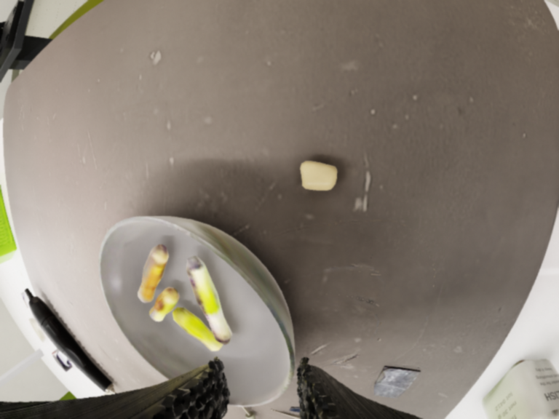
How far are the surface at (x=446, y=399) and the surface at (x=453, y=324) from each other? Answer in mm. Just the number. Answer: 62
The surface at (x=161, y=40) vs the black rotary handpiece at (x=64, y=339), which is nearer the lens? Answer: surface at (x=161, y=40)
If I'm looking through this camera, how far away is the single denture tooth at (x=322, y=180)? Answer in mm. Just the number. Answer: 73
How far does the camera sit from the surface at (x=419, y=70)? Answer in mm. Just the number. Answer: 60
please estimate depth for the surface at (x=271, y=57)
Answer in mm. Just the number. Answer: 72
